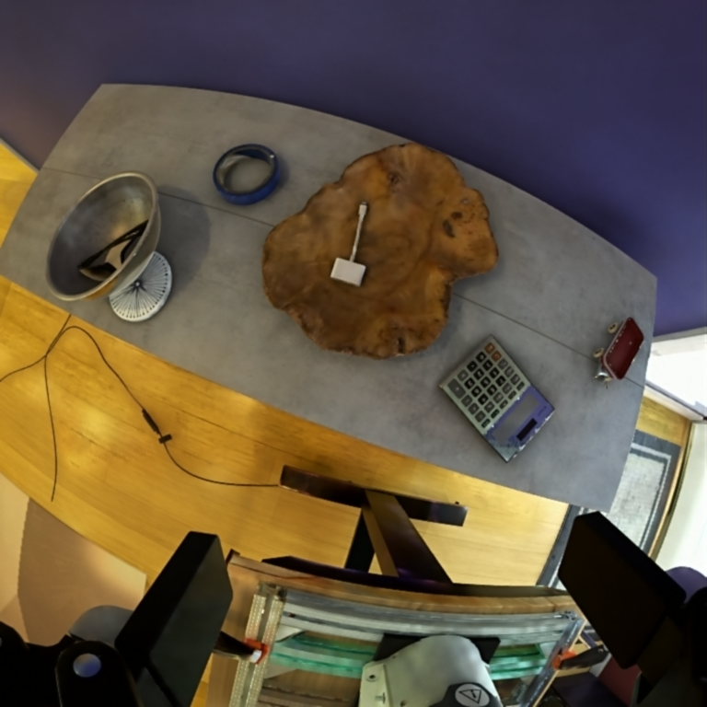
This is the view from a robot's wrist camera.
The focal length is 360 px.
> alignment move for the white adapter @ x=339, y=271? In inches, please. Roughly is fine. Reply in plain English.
Pointing the fingers straight at the white adapter @ x=339, y=271 calls for a shift of 1 in left and 4 in up.
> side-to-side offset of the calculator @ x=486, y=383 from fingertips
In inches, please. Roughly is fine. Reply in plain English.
In the left-right direction, the calculator @ x=486, y=383 is displaced from the claw by 6 in right.
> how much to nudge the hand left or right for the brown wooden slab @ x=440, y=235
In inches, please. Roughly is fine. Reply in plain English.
Measured left/right from the fingertips, the brown wooden slab @ x=440, y=235 sits 4 in right.
